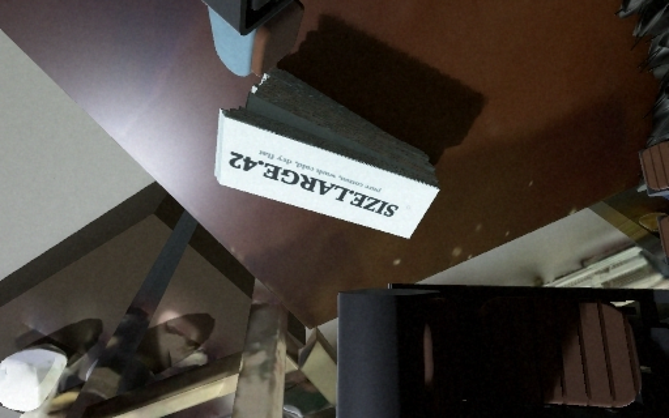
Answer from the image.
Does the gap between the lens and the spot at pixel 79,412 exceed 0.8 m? no
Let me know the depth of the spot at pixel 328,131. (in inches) I'd estimate 6.8 in.
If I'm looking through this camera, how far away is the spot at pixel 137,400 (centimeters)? Close to 37.6 cm.
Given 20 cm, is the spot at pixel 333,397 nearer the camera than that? no
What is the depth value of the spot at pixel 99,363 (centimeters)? Roughly 45.6 cm.
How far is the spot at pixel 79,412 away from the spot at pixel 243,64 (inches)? I get 20.5 in.
